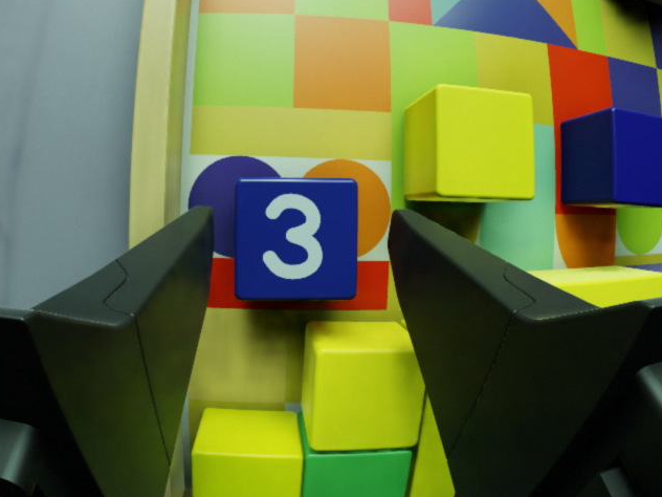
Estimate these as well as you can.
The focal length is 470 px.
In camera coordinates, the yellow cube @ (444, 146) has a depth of 111 mm.
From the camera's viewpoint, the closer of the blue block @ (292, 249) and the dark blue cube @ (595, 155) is the blue block.
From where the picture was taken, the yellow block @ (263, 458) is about 111 mm away.
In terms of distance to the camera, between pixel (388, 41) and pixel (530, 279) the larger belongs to pixel (388, 41).
